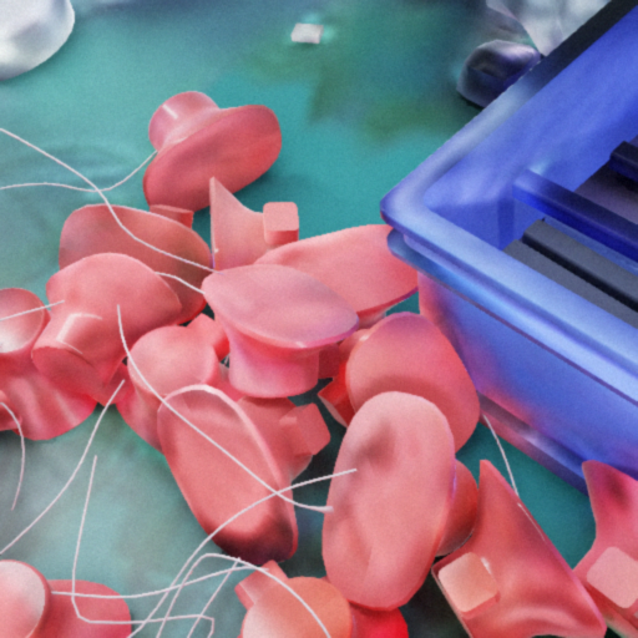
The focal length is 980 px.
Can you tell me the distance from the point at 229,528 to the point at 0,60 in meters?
0.376

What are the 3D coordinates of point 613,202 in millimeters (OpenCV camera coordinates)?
(127, -50, 421)

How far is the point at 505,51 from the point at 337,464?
0.288 metres

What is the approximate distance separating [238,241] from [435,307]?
10.6cm

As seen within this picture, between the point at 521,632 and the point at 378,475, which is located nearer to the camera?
the point at 521,632

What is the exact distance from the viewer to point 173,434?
0.401 m

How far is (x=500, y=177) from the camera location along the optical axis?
42.0 centimetres

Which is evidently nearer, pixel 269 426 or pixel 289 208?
pixel 269 426

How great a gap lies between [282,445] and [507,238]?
0.149 m

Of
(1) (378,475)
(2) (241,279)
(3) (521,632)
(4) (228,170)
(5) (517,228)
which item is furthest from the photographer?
(4) (228,170)

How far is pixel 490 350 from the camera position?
1.319 feet

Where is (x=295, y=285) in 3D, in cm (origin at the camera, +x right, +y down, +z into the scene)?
(-1.0, -1.4, 41.9)

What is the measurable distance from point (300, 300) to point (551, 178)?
0.466ft

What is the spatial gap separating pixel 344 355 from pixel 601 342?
0.424 feet

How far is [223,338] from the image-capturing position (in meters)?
0.436

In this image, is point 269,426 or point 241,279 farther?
point 241,279

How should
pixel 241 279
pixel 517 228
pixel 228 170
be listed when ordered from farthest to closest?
pixel 228 170
pixel 517 228
pixel 241 279

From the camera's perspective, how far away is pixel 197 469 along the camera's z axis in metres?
0.401

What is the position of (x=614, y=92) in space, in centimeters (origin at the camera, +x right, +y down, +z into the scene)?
(14.0, -10.7, 46.3)

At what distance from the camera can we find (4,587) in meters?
0.372

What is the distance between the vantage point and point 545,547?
0.345 meters

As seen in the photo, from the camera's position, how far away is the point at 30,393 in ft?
1.506

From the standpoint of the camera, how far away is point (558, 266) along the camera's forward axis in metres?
0.391
